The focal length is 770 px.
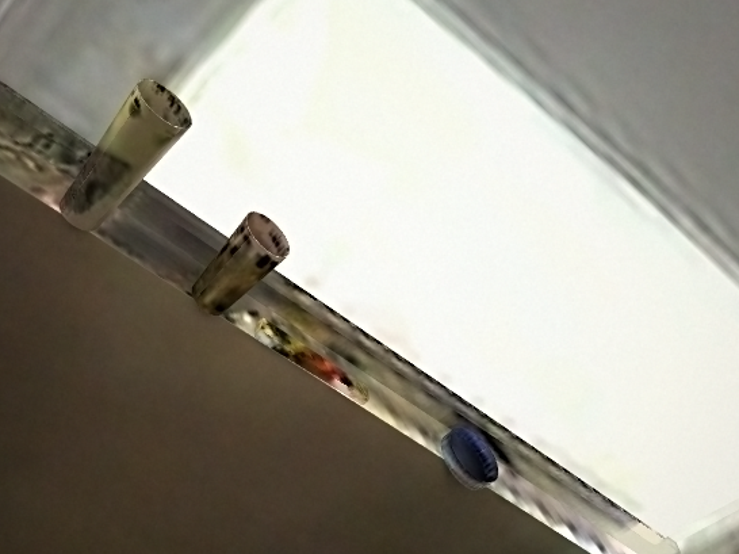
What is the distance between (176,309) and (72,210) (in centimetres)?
16.7

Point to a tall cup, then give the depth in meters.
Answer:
(157, 121), 0.735 meters

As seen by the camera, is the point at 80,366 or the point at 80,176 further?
the point at 80,366

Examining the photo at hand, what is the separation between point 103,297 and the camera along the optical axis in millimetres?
884

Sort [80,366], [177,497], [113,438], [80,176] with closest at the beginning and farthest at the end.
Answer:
[80,176], [80,366], [113,438], [177,497]

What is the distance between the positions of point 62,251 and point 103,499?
430 millimetres

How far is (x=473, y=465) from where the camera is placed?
1102mm

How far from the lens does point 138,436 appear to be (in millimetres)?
1024

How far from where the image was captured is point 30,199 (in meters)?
0.805

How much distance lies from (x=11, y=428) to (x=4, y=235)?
0.312 meters

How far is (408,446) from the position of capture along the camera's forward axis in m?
1.048

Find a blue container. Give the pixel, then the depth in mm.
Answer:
[463, 465], 1084 mm

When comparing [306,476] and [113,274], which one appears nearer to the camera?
[113,274]

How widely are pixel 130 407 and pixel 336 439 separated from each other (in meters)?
0.272

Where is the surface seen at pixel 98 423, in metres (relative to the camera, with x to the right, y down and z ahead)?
(-0.356, 0.191, 1.007)

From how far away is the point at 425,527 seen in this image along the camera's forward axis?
1.154m

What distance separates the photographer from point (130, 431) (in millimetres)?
1017

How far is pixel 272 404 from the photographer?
99.4 cm

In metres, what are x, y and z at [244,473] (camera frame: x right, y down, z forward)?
(-0.174, 0.272, 1.072)
